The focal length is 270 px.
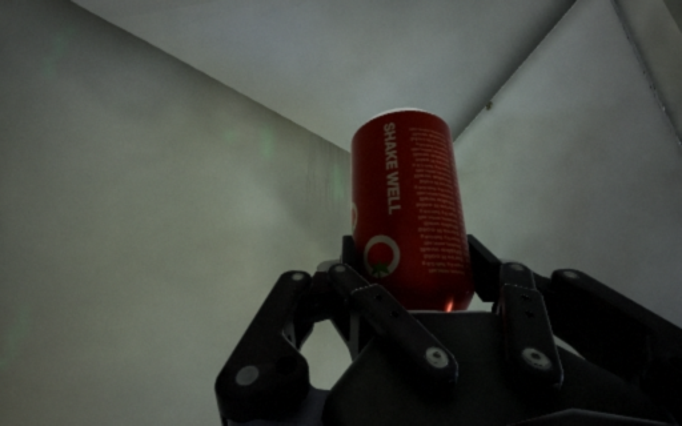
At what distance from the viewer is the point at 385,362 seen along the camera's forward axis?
77 millimetres

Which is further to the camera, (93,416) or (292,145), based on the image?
(292,145)

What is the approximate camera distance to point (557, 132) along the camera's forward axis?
0.696 ft

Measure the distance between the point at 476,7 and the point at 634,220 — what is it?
193mm

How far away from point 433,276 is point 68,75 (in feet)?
1.012

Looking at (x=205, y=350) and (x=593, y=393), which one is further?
(x=205, y=350)

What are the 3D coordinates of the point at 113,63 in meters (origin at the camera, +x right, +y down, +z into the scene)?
(-0.201, -0.133, 0.242)

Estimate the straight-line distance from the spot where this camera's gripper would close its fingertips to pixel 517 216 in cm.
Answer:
14.6

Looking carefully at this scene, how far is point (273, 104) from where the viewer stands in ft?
1.088

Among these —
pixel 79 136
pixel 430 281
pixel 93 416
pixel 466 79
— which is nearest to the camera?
pixel 430 281

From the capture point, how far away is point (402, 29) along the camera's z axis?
24.2 cm

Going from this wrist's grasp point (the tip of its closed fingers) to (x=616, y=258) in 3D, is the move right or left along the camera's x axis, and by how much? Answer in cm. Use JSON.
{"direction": "right", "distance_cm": 12.9}

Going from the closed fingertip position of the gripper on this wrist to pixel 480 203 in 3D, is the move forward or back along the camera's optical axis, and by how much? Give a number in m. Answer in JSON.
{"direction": "forward", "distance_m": 0.134}

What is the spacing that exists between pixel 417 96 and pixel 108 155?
30.7cm

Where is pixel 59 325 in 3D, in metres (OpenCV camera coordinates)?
(-0.189, 0.075, 0.183)

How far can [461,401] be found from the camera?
6.6 centimetres

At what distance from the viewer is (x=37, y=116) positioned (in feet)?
0.657

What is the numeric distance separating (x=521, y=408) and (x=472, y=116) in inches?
13.97

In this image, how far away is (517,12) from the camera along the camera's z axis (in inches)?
8.94

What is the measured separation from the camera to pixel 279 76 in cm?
29.1

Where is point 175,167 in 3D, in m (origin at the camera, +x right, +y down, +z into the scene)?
(-0.156, -0.043, 0.257)

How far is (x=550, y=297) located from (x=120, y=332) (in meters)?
0.272

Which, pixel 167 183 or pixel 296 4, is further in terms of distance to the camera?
pixel 167 183

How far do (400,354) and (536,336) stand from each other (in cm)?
3.9

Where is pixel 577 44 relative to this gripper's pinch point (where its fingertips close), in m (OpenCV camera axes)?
(0.133, -0.142, 0.027)

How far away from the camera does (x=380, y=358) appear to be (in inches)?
3.08

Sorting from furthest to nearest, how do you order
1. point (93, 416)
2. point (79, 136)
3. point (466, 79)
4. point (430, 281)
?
point (466, 79) > point (79, 136) > point (93, 416) > point (430, 281)
